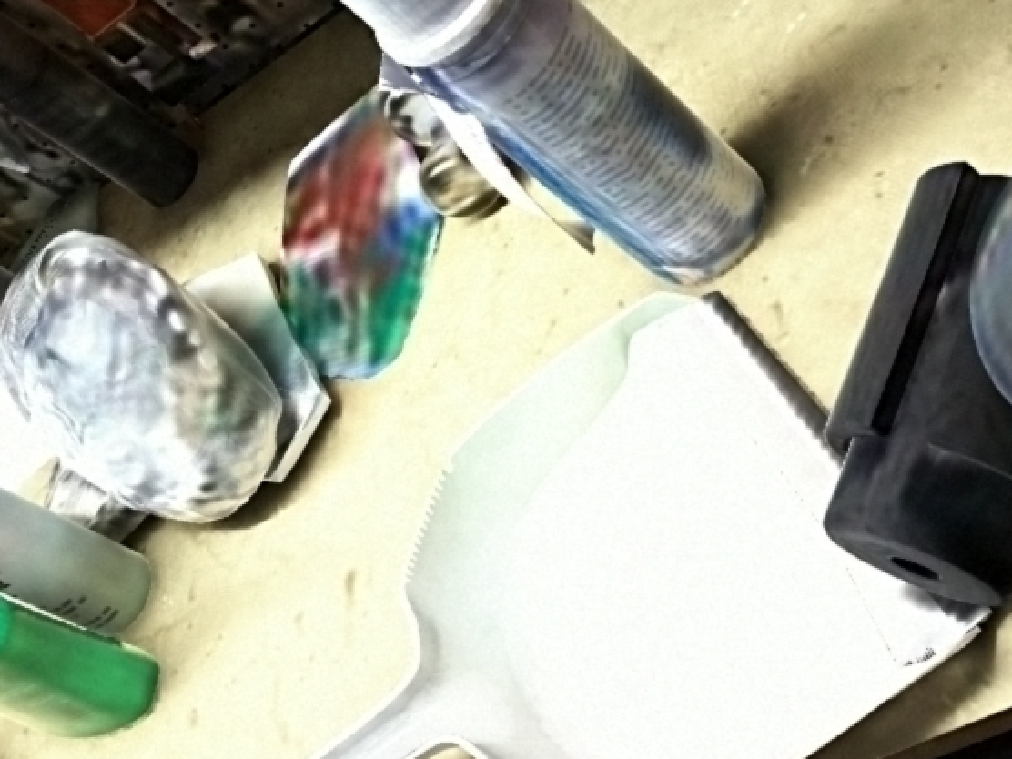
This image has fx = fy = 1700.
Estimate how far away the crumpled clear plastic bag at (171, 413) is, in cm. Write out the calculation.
Physical size ~ 17.9 cm
Edge pixels: (12, 281), (258, 485)
Apparent size = sqrt((258 - 12)**2 + (485 - 281)**2) = 320 px
Distance = focal length * physical size / apparent size = 1700 * 17.9 / 320 = 95.1 cm
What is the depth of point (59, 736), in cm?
97.4
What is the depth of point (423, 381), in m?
0.91
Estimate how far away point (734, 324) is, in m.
0.78
